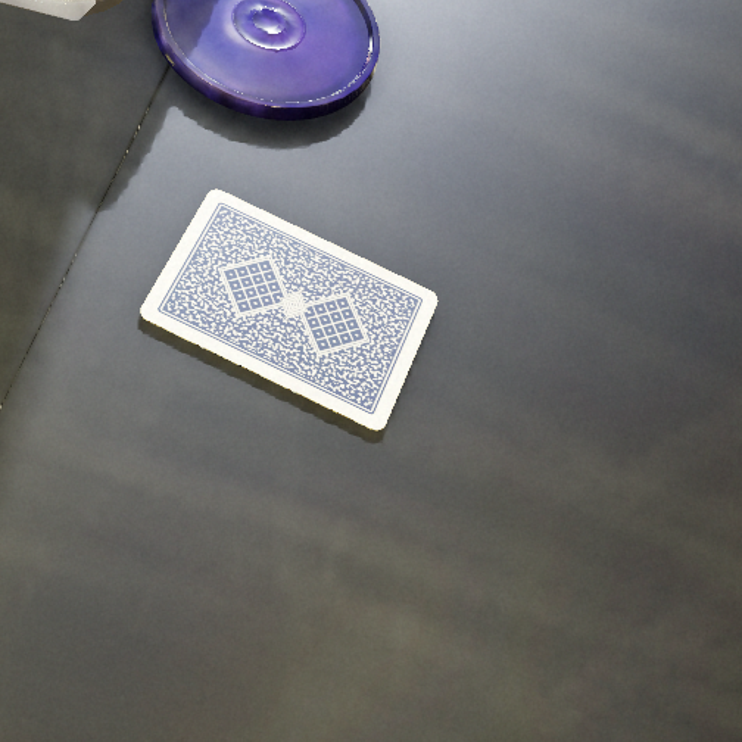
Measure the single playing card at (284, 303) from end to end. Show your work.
Actual span ~ 8.9 cm
Opposite edges: (173, 251), (410, 364)
Apparent span = sqrt((410 - 173)**2 + (364 - 251)**2) = 263 px
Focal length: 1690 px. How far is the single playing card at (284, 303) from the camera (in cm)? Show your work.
Distance from the camera = focal length * actual span / apparent span = 1690 * 8.9 / 263 = 57.2 cm
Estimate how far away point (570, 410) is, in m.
0.575
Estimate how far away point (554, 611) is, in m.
0.525
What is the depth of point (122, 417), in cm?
52.9
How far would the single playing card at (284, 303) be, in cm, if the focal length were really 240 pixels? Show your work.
Distance from the camera = focal length * actual span / apparent span = 240 * 8.9 / 263 = 8.1 cm
